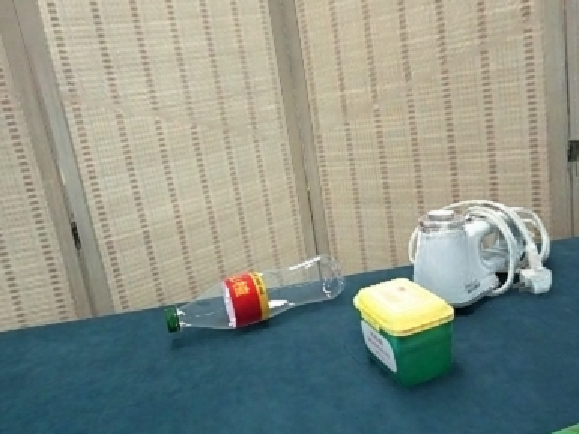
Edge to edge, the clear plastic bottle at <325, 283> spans 63 mm.
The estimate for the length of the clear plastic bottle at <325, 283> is 216 mm.
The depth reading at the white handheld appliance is 557 mm.
